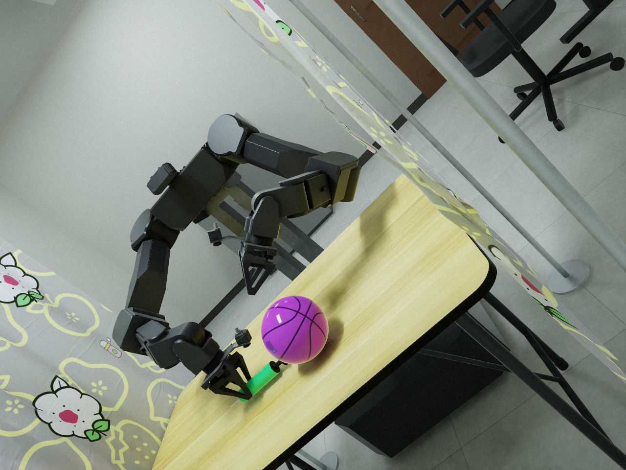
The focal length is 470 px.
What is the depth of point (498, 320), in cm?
170.1
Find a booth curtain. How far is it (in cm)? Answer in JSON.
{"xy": [430, 185], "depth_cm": 82.6}
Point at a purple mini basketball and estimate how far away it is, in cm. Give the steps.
Pixel: (297, 329)
Endpoints: (294, 295), (294, 364)
Span in the image = 364 - 295 = 69 px
Physical span ≈ 12.8 cm
Distance = focal length · physical span / span in the image = 470 · 12.8 / 69 = 87.2 cm
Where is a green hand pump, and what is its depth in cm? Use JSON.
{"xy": [263, 379], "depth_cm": 99.2}
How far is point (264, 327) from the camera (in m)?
0.890
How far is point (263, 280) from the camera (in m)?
0.943
